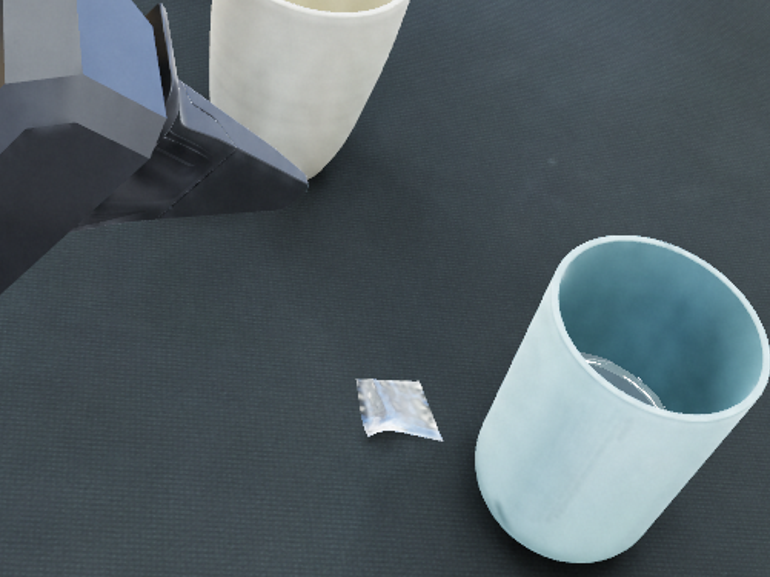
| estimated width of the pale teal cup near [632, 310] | 0.067 m. |
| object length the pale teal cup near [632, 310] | 0.113 m. |
